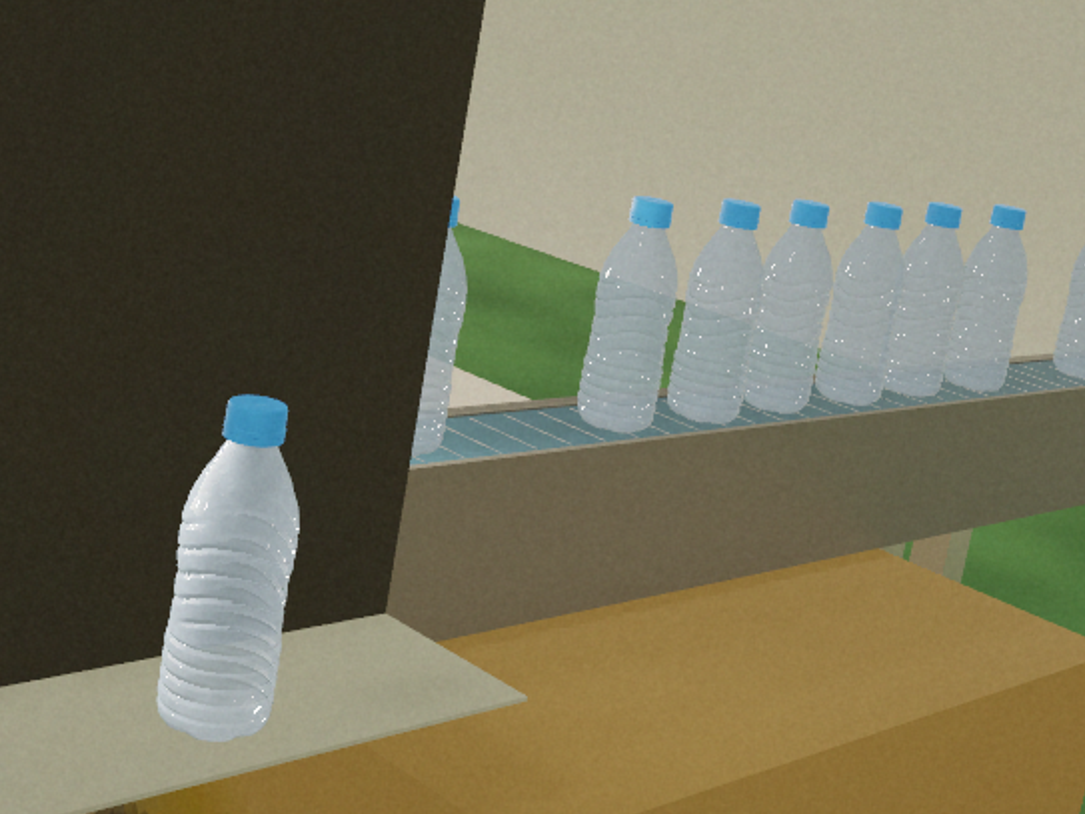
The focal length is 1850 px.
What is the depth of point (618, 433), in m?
1.48
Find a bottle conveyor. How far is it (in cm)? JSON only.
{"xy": [468, 451], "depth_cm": 135.8}
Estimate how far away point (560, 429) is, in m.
1.46
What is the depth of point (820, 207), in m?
1.60
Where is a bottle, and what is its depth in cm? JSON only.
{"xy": [854, 361], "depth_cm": 169.2}
